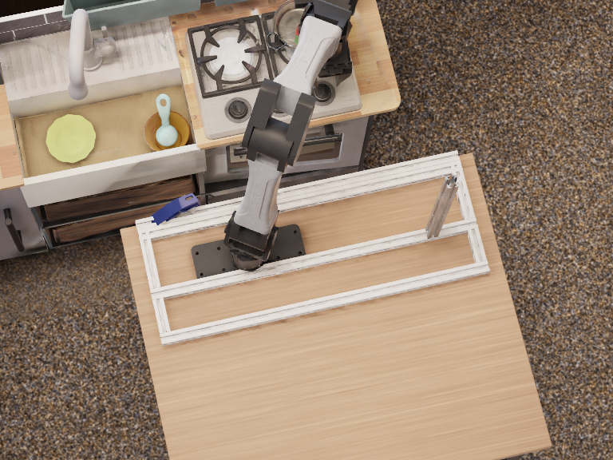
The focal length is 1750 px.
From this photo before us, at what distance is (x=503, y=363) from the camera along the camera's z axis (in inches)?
122.89

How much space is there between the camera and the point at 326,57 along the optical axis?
289.1 cm

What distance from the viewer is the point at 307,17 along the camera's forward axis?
2.905 metres

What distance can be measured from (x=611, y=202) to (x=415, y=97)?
0.477 m

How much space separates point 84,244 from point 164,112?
54.0 cm

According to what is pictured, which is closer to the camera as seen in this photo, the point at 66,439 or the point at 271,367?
the point at 271,367

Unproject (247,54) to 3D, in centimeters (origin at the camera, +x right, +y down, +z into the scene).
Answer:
(-11.0, -32.3, 323.6)

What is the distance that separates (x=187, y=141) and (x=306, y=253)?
0.337 m

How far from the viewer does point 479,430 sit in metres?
3.089

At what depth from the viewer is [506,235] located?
3733mm

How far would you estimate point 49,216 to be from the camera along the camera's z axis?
3.484m

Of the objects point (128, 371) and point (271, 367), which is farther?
point (128, 371)

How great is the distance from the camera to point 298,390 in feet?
10.156

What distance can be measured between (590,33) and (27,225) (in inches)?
51.73

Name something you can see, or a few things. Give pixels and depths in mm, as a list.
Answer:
- tap lever (107, 49): 3189 mm
- yellow green plate (66, 144): 3292 mm
- faucet (77, 61): 2985 mm

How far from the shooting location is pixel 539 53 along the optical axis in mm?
3844

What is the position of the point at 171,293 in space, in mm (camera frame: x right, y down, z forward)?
(-240, 113, 3112)
